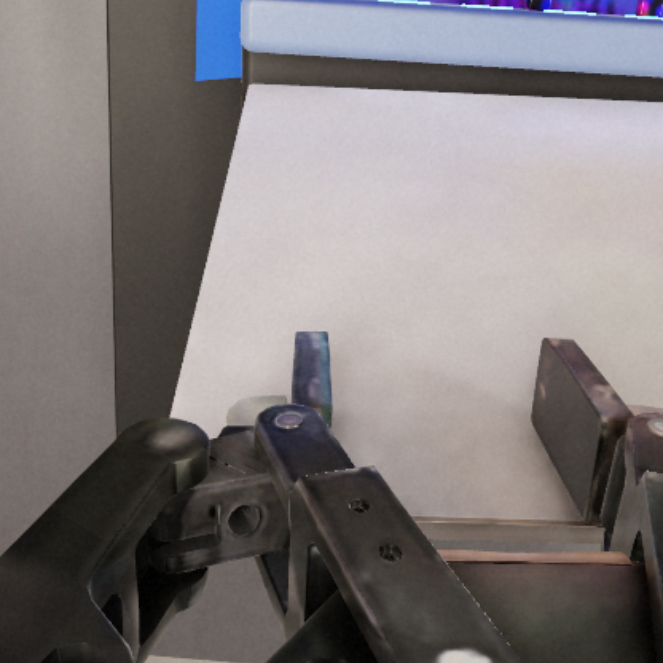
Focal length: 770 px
> which one closer to camera, point (141, 396) or point (399, 50)?
Point (399, 50).
> What is the depth value of point (359, 109) in millimetres?
~337 mm.
> What is the distance between the camera and point (555, 163) in millimetres?
~299 mm.
> Could you estimate how far point (376, 404) is from the camera in millimetres?
~179 mm.
> How far would I have to move to get from point (359, 109) to point (555, 163) in a straight line in millimetres?
~91 mm.
> 500 mm — is point (437, 110) closer than that to the camera?
Yes.
> Estimate the distance that separates point (437, 110) and point (141, 396). Measure in millimetres.
~246 mm.
> depth from camera for point (153, 357)
Measure in millimetres.
~454 mm.
